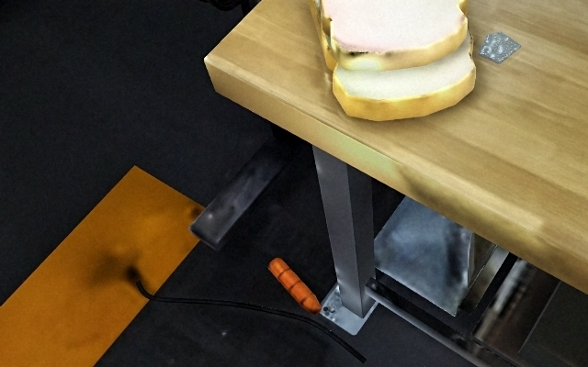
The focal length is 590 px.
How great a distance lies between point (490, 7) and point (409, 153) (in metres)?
0.145

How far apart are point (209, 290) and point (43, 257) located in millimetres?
376

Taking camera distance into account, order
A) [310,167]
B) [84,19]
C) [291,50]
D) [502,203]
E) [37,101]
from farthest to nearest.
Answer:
1. [84,19]
2. [37,101]
3. [310,167]
4. [291,50]
5. [502,203]

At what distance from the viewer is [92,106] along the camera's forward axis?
1445 mm

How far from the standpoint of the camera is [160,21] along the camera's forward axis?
156.6 centimetres

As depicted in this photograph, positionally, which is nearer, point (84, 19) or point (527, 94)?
point (527, 94)

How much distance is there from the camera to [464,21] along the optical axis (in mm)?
395

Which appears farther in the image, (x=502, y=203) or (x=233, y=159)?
(x=233, y=159)

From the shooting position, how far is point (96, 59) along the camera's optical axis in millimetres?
1526

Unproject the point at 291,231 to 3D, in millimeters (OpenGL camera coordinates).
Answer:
(-5, -98, -1203)

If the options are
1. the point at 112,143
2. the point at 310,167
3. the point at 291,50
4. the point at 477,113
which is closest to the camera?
the point at 477,113

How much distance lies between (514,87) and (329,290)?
774mm

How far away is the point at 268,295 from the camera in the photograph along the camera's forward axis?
1.139 metres

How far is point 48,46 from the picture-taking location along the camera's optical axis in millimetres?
1574

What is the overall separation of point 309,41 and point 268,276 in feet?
2.508

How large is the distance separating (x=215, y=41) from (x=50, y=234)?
614 mm

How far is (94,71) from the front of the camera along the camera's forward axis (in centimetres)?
150.6

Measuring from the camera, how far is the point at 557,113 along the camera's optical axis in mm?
394

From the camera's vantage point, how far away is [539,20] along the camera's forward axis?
43.6cm

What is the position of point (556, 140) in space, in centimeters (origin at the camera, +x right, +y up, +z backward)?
(16.9, 2.8, -38.3)

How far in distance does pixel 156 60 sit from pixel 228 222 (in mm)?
574

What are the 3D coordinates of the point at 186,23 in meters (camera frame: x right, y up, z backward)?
(-0.282, 0.419, -1.550)

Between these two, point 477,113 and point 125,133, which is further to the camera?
point 125,133
